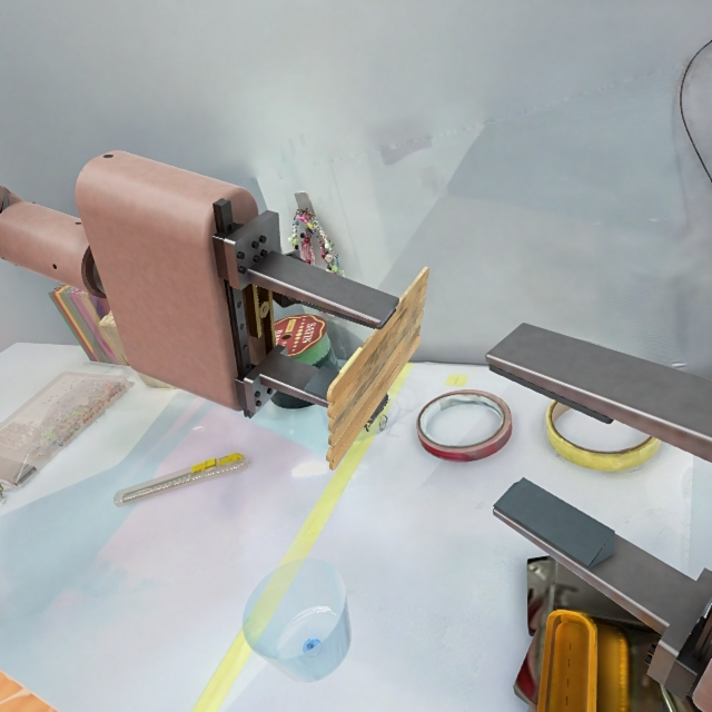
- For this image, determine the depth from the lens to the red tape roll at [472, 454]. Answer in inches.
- about 17.4 in
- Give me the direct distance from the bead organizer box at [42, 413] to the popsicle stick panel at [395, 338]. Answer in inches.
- about 22.9 in
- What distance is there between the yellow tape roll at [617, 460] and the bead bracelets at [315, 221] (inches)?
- about 13.2 in
